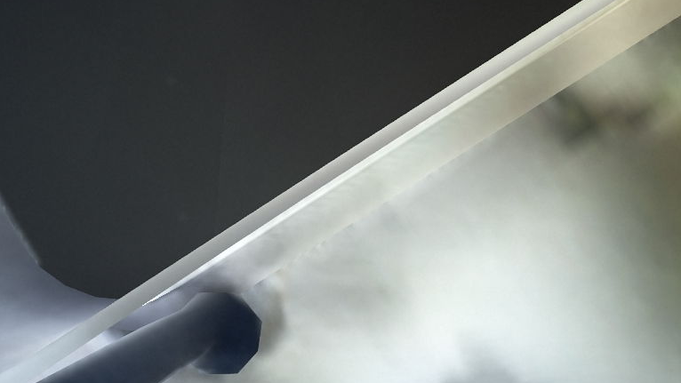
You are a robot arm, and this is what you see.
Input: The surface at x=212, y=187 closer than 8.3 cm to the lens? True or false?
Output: false
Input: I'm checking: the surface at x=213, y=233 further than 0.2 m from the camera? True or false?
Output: false
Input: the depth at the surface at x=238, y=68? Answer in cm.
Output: 10.6 cm
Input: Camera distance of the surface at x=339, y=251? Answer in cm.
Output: 10.8 cm
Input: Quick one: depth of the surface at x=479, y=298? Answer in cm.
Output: 10.6 cm
